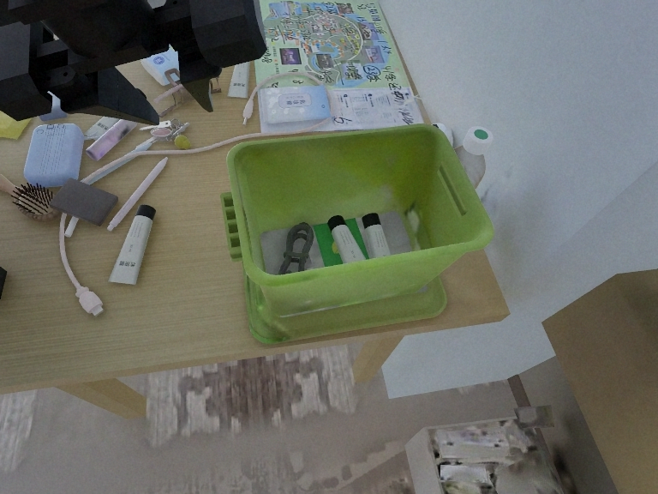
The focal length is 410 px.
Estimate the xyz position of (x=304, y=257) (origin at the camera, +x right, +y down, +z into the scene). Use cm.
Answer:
(-3.3, 1.4, 55.0)

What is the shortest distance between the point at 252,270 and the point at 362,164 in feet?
0.745

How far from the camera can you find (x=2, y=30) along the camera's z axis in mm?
271

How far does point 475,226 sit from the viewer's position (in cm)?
45.4

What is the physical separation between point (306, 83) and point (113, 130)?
0.347m

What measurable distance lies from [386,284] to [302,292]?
11.0 centimetres

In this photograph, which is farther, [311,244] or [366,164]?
[311,244]

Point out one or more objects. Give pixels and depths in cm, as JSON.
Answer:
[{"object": "light blue power bank", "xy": [63, 147], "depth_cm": 61.5}, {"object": "white tube", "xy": [137, 238], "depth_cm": 55.8}, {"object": "pink charging cable", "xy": [157, 152], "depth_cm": 65.3}, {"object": "green bin", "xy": [385, 158], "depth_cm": 53.1}]

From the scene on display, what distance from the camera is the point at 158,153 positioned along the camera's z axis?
2.145ft

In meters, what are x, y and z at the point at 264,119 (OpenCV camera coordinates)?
(-0.111, -0.218, 0.703)

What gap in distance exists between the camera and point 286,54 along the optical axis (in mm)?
815

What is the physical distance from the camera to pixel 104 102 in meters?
0.290

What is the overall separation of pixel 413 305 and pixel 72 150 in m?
0.551

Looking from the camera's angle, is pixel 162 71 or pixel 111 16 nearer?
pixel 111 16

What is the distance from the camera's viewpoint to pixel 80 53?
0.813 feet

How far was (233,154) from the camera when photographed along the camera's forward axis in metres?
0.451

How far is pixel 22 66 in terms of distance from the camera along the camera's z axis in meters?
0.260

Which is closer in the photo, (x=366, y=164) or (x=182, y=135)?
(x=366, y=164)
